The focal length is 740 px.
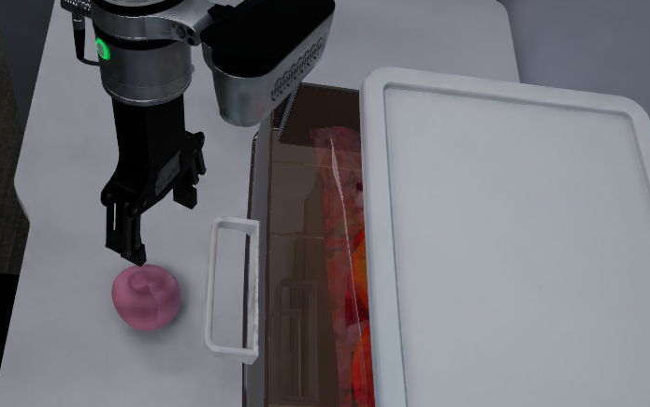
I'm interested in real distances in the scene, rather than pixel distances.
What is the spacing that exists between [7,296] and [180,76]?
1161mm

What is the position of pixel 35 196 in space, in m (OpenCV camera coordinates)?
(-0.303, -0.007, 0.764)

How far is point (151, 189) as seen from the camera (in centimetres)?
50.7

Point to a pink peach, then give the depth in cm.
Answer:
(141, 288), 70.0 cm

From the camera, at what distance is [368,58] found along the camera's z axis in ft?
3.13

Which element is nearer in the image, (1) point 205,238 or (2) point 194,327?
(2) point 194,327

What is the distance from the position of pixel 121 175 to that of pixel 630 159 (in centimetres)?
38.2

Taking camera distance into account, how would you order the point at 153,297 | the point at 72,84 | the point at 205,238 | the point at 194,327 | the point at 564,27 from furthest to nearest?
the point at 564,27
the point at 72,84
the point at 205,238
the point at 194,327
the point at 153,297

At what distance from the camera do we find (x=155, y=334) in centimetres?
72.5

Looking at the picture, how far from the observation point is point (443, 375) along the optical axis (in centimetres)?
45.9

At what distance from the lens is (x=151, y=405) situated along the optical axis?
2.274ft

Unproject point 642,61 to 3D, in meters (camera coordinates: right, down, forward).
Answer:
(0.319, -0.143, 0.755)

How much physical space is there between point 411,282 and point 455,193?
8.0 centimetres

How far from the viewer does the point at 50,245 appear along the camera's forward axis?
74.3cm

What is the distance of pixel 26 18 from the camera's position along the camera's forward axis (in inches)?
49.64

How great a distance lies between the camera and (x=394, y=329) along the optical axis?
46.1 cm

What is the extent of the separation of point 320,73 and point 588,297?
0.51 m

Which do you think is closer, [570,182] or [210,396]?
[570,182]
